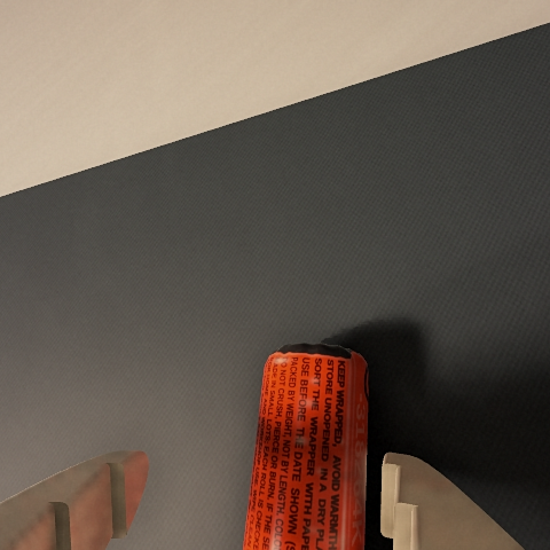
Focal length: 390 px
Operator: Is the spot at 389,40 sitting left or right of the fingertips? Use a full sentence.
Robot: With the gripper as reference, the spot at 389,40 sits to the right.
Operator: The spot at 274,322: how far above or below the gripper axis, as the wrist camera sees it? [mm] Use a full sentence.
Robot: Relative to where the jaws point in the wrist view, the spot at 274,322 is 18 millimetres up.
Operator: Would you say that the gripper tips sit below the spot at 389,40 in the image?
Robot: Yes.
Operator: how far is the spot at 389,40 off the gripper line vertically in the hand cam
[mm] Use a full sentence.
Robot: In the gripper's frame, the spot at 389,40's up/down displacement from the approach line is 95 millimetres up.
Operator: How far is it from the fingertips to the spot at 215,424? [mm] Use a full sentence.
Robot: The spot at 215,424 is located 21 millimetres from the end effector's fingertips.
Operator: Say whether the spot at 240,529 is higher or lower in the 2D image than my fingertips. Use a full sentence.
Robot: In the 2D image, the spot at 240,529 appears lower than the fingertips.
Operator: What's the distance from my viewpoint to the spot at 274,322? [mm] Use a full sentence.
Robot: The spot at 274,322 is at a depth of 89 millimetres.
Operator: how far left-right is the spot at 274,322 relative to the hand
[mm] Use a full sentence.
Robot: The lateral move that lines the hand up with the spot at 274,322 is 4 millimetres to the right.
